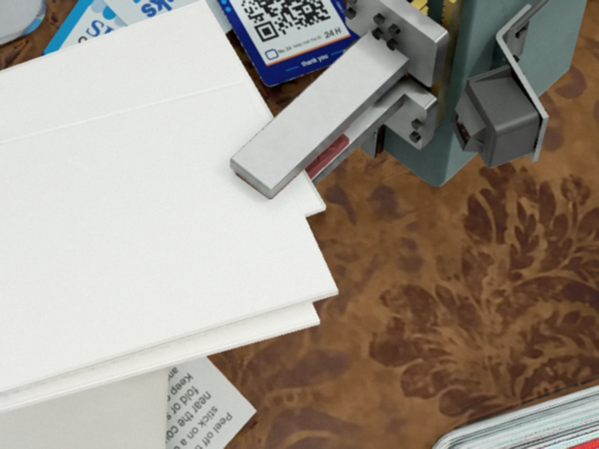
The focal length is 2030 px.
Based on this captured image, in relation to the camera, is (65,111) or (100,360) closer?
(100,360)

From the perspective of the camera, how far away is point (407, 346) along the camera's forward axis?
2.849ft

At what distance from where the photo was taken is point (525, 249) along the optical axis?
0.89 metres

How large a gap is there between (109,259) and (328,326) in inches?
9.64

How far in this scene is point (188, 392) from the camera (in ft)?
2.80

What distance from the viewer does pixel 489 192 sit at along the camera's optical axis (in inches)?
35.39

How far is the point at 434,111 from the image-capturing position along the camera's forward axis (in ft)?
2.27

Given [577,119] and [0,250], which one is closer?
[0,250]

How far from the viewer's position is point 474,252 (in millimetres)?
887

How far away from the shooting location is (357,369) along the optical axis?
863mm

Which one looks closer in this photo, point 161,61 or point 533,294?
point 161,61

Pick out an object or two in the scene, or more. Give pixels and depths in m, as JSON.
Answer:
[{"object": "white cards", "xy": [120, 370], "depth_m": 0.623}]

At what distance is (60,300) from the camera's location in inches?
24.81

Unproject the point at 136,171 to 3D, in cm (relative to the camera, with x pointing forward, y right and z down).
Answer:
(65.5, -5.3, -1.7)

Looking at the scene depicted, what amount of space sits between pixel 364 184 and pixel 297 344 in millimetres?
81

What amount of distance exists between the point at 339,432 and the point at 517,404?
77mm

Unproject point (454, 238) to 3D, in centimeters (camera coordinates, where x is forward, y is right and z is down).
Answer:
(88.9, 6.8, 0.6)

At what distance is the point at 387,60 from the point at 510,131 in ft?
0.15
